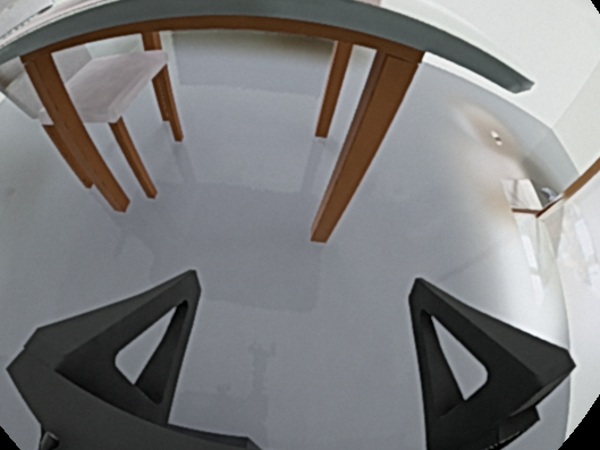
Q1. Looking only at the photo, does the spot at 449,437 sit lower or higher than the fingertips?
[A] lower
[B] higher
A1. A

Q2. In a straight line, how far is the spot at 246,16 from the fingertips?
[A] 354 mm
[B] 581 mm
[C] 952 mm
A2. A

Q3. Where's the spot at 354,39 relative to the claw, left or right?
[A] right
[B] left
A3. A

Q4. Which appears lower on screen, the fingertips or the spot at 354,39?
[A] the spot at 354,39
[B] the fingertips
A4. B

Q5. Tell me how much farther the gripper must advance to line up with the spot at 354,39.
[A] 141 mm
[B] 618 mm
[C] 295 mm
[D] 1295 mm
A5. C

